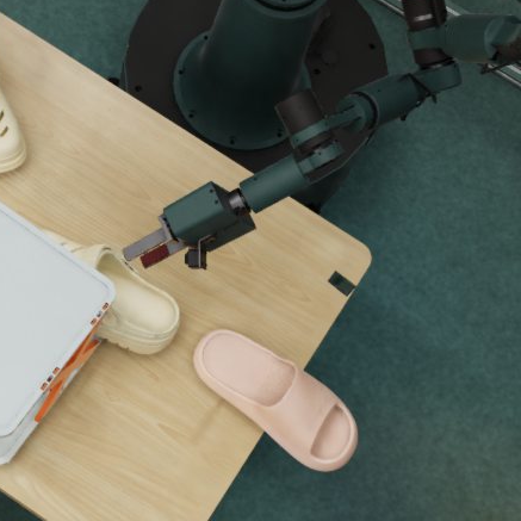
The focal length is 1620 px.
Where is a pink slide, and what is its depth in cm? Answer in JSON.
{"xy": [308, 435], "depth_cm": 221.8}
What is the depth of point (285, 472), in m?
2.901
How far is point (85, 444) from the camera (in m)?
2.242
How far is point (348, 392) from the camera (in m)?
2.974
